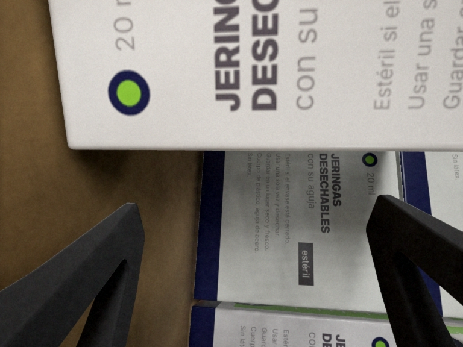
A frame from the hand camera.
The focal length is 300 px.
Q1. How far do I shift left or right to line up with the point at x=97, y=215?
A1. left by 6.1 centimetres

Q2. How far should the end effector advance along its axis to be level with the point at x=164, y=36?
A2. roughly 3.3 centimetres

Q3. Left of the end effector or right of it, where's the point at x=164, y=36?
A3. left

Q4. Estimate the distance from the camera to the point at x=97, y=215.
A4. roughly 12.2 centimetres

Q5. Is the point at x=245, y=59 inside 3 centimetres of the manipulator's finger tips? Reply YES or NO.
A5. NO

